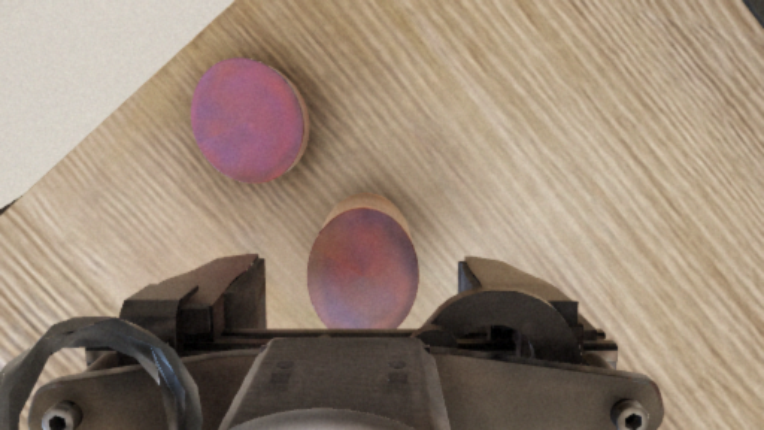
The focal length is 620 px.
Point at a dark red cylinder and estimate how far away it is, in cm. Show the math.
Position in the image: (375, 291)
Edges: (309, 260), (417, 260)
Size in the image = 417 - 309 = 108 px
Real size ≈ 3.2 cm
Distance from the camera = focal length * real size / size in the image = 620 * 3.2 / 108 = 18.4 cm
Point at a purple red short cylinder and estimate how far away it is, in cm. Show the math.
Position in the image: (239, 106)
Edges: (194, 94), (304, 149)
Size in the image = sqrt((304 - 194)^2 + (149 - 94)^2) = 123 px
Real size ≈ 3.9 cm
Distance from the camera = focal length * real size / size in the image = 620 * 3.9 / 123 = 19.7 cm
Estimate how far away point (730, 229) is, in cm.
22.5
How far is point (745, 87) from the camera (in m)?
0.218
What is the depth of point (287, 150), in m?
0.202
